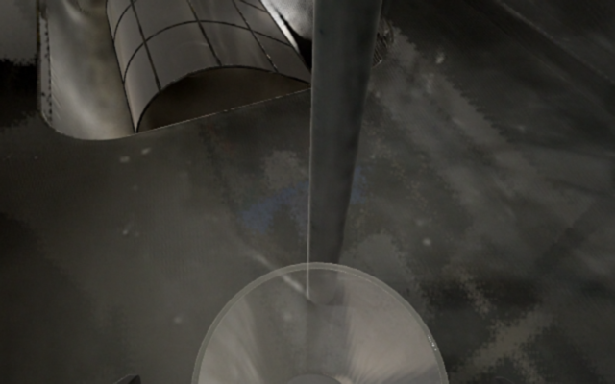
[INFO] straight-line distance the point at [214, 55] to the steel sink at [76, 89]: 15.8 centimetres.
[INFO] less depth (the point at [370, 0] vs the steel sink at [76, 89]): The point at [370, 0].
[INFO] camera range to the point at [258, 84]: 52.6 centimetres.
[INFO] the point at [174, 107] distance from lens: 49.8 centimetres.
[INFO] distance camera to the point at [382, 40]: 41.7 centimetres.
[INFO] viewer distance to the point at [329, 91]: 10.4 centimetres.
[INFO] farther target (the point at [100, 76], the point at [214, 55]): The point at [100, 76].
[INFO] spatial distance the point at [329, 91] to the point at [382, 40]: 34.8 centimetres.
